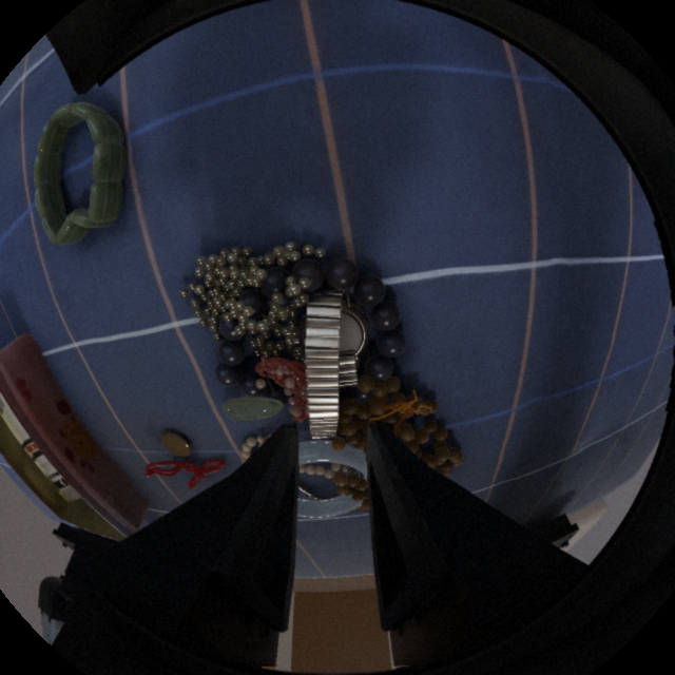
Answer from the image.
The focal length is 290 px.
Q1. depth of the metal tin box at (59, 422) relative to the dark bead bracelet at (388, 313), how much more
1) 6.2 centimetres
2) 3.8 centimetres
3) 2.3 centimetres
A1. 3)

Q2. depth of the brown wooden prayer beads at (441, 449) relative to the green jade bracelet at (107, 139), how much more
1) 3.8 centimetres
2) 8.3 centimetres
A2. 2)

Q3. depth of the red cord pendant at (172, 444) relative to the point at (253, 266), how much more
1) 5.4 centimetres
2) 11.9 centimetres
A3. 1)

